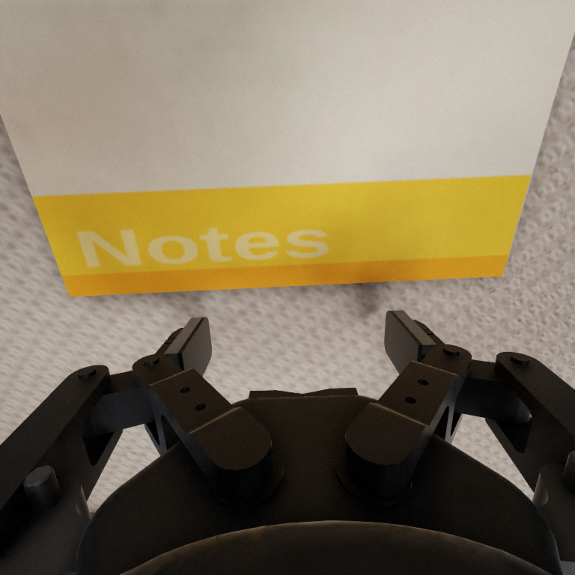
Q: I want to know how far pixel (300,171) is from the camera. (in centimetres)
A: 12.7 cm.
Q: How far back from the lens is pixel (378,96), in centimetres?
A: Somewhere near 11.6 cm.
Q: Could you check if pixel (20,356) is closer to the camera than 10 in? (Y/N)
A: Y
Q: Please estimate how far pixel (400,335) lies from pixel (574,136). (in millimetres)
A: My estimate is 115 mm.
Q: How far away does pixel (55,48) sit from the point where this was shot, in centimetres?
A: Depth: 10.7 cm.
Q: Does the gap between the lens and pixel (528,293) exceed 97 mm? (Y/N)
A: Y
